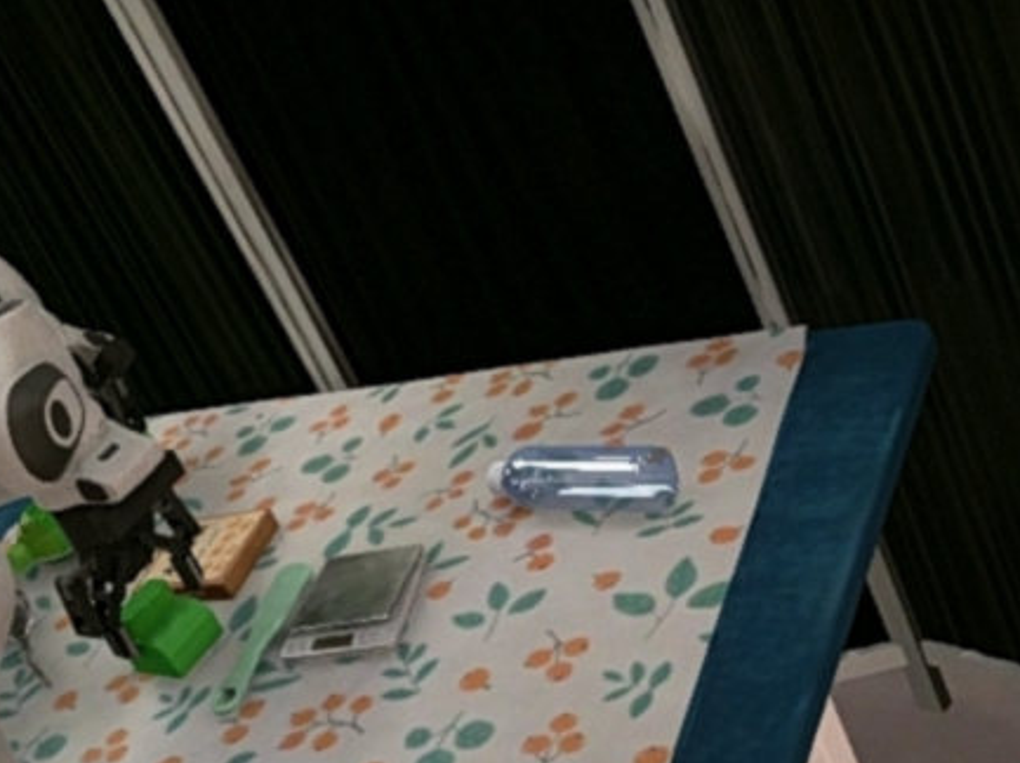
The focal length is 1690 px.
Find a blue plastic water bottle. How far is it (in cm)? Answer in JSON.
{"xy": [632, 483], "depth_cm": 139.7}
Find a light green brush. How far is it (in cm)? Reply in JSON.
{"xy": [293, 575], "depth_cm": 151.7}
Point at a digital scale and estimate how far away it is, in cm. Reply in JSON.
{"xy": [363, 599], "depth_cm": 144.9}
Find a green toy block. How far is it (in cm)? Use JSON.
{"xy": [166, 634], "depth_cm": 149.6}
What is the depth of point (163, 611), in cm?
152.5
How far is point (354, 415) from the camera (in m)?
1.805
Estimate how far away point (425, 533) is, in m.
1.539
